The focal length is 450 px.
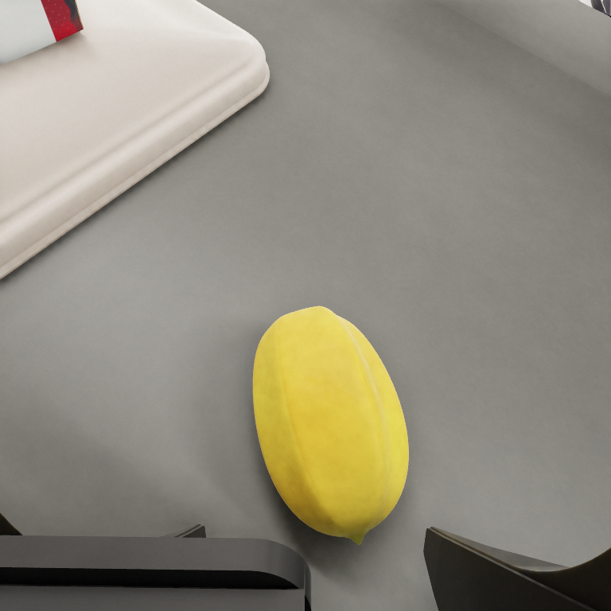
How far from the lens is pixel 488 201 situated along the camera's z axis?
0.28 metres

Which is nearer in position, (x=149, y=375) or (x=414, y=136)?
(x=149, y=375)

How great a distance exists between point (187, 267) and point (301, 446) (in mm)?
114

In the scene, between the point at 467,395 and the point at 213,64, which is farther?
the point at 213,64

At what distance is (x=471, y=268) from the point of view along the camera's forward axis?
248mm

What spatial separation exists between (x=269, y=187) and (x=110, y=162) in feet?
0.27

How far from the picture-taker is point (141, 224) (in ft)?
0.74

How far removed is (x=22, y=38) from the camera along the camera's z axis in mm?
235

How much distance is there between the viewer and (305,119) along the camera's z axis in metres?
0.28

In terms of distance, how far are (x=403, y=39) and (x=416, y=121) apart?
91 millimetres

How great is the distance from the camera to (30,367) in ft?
0.60

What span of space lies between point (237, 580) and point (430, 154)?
289mm

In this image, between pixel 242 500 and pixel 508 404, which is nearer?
pixel 242 500

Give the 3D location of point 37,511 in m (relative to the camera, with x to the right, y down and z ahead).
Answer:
(-0.095, 0.073, 0.161)

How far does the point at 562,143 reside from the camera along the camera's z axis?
1.032 feet

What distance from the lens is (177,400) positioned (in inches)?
7.39

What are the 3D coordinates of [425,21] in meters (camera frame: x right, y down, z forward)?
(0.095, -0.226, 0.361)
